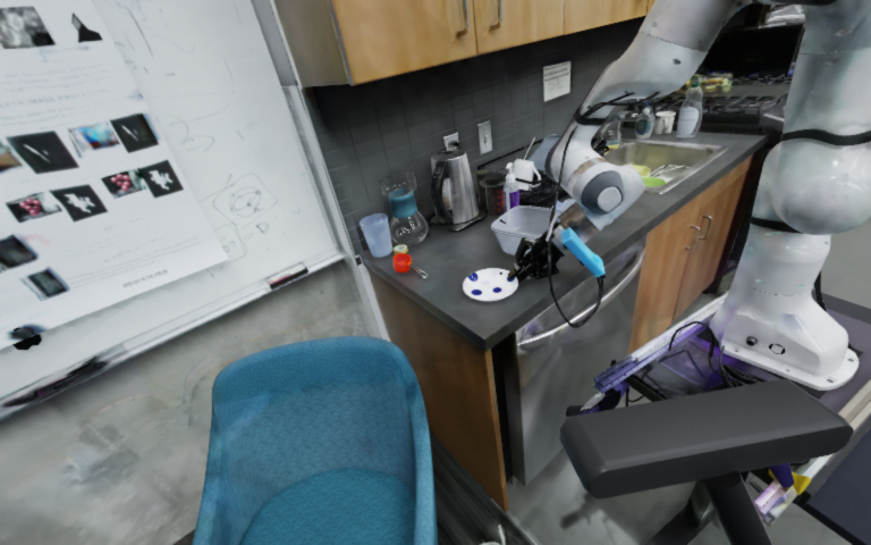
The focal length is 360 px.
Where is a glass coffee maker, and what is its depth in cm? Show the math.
Pixel: (405, 214)
Edges: (395, 174), (412, 245)
Size in the image = sqrt((412 - 395)^2 + (245 - 174)^2) = 73 px
Actual size ≈ 23.5 cm
Depth = focal length * actual size / size in the image = 360 * 23.5 / 73 = 115.9 cm
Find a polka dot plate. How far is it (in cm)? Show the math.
Pixel: (474, 283)
Edges: (462, 284), (518, 284)
Size in the image = 518 - 462 = 56 px
Actual size ≈ 14.0 cm
Depth = focal length * actual size / size in the image = 360 * 14.0 / 56 = 90.0 cm
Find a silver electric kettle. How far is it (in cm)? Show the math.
Pixel: (458, 204)
Edges: (443, 151), (459, 223)
Size in the image = sqrt((459 - 443)^2 + (223 - 151)^2) = 74 px
Actual size ≈ 24.1 cm
Depth = focal length * actual size / size in the image = 360 * 24.1 / 74 = 117.2 cm
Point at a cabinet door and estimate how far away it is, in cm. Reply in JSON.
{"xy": [702, 271], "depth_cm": 171.4}
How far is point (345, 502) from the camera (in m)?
0.961
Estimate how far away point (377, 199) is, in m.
1.184
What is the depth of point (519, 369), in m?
0.903
